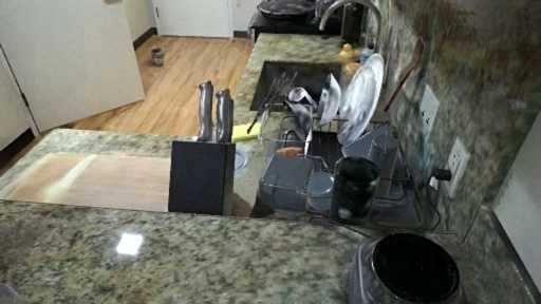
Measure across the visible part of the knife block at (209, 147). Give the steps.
True span ≈ 15.0 cm
Edge pixels: (172, 145), (235, 149)
Span in pixels = √((235 - 172)² + (149 - 145)²) = 63 px
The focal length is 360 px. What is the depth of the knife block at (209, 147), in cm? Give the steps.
Distance = focal length · true span / span in pixels = 360 · 15.0 / 63 = 85.7 cm
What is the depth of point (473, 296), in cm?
61.5
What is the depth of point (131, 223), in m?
0.746
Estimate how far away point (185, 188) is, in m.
0.808
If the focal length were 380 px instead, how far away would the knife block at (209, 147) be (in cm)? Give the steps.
Distance = focal length · true span / span in pixels = 380 · 15.0 / 63 = 90.5 cm
